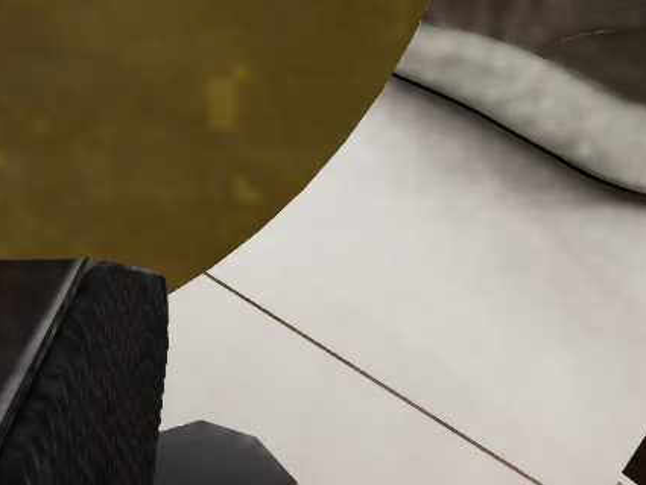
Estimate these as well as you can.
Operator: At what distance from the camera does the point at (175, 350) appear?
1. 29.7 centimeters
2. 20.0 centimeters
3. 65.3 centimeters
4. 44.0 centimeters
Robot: 1. 29.7 centimeters
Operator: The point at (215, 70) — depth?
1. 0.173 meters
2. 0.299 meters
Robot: 1. 0.173 meters
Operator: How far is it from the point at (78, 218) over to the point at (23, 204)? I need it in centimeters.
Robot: 0.9 centimeters.
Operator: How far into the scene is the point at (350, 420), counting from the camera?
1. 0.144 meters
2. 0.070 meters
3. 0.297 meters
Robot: 3. 0.297 meters
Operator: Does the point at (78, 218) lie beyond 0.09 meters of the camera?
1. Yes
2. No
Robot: 1. Yes
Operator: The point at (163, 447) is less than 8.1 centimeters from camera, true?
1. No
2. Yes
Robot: 1. No
